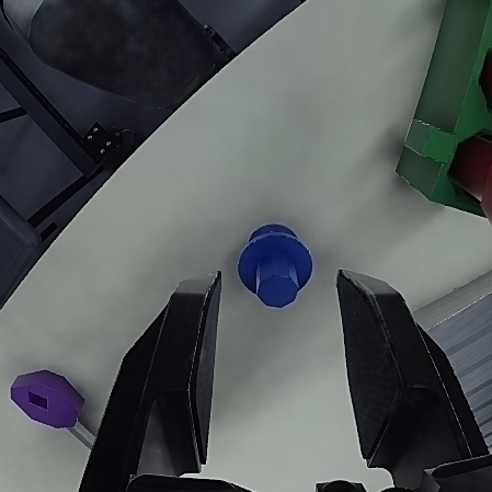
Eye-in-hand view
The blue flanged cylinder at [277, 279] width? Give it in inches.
around 0.9 inches
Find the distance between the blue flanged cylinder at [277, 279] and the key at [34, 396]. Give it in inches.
around 6.2 inches
